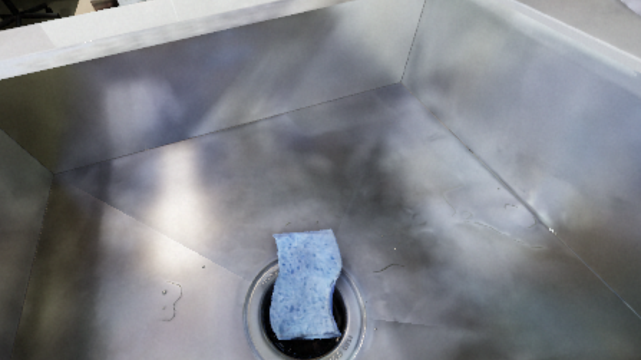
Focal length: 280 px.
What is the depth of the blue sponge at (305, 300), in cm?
26.9
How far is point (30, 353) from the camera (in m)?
0.267
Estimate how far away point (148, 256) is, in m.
0.327
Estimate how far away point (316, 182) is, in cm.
37.3
